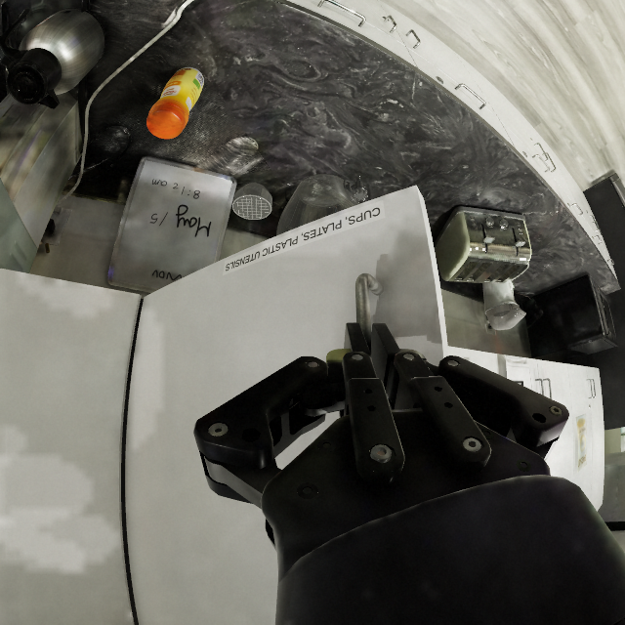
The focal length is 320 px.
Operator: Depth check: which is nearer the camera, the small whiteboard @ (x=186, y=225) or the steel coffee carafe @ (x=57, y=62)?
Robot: steel coffee carafe
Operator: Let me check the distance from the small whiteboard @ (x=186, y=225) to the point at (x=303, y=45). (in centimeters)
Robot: 51.4
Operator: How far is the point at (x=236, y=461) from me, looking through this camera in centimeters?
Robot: 7.9
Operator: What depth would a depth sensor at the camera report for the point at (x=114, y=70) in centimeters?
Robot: 43.5
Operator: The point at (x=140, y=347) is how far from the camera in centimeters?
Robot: 38.4
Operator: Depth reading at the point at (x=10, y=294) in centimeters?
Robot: 30.8
